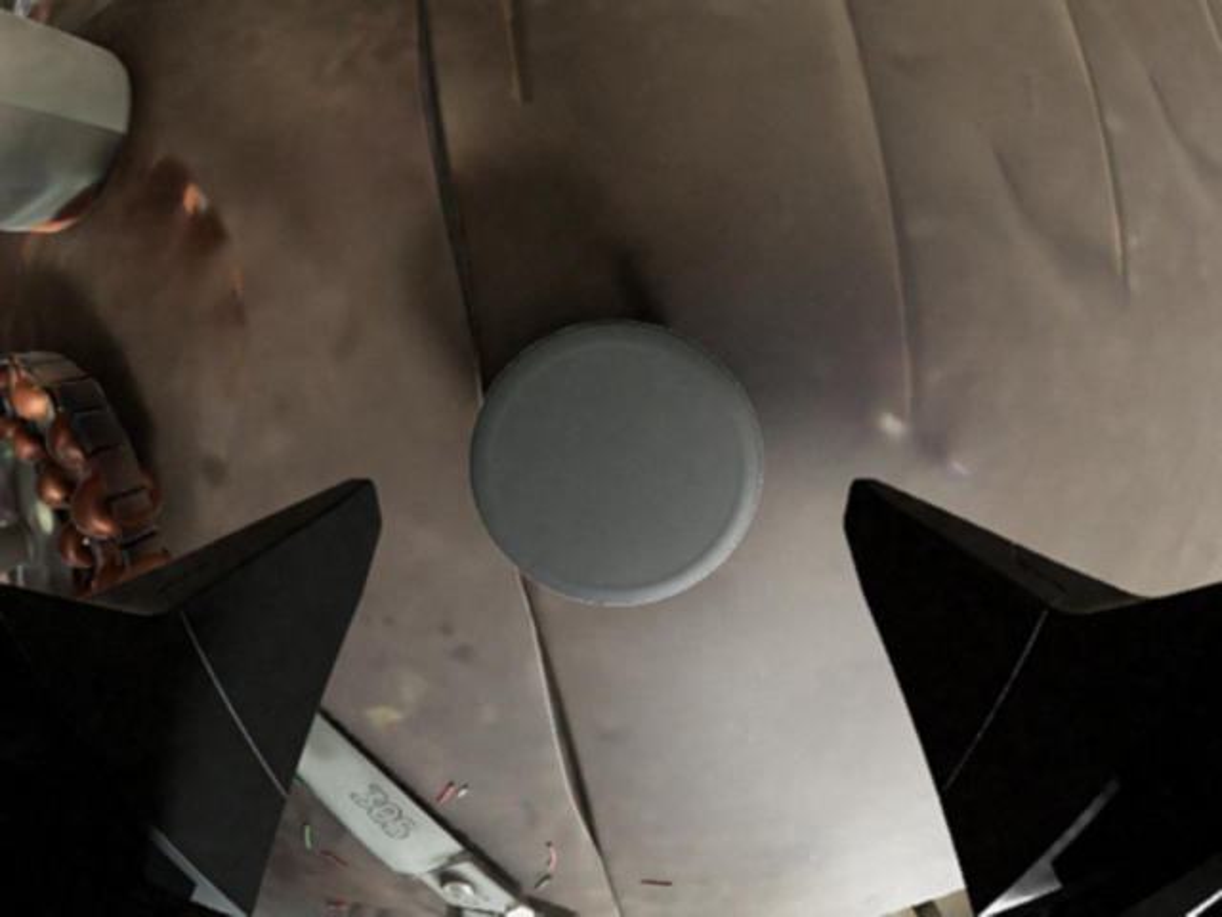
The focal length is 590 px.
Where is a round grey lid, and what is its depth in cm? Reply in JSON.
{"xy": [594, 417], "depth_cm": 12.2}
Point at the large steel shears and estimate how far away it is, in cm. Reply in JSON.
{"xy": [335, 776], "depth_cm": 19.9}
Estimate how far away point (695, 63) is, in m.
0.14
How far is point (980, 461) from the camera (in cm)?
17.1
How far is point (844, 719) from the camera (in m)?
0.20
